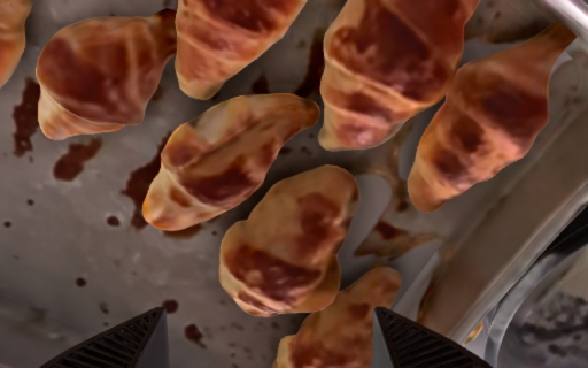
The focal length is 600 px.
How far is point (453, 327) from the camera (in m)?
0.293
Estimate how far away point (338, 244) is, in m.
0.288
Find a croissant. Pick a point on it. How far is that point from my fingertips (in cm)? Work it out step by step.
Where the fingertips would meet: pixel (271, 336), depth ~ 19.7 cm
Croissant: pixel (488, 131), depth ~ 25.4 cm
Forward = object depth - fingertip depth = 25.4 - 19.7 = 5.7 cm
Right of the fingertips ~ 9.0 cm
Down from the fingertips ~ -7.2 cm
Total distance = sqrt(forward**2 + right**2 + down**2) = sqrt(5.7**2 + 9.0**2 + (-7.2)**2) = 12.9 cm
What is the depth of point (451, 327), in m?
0.294
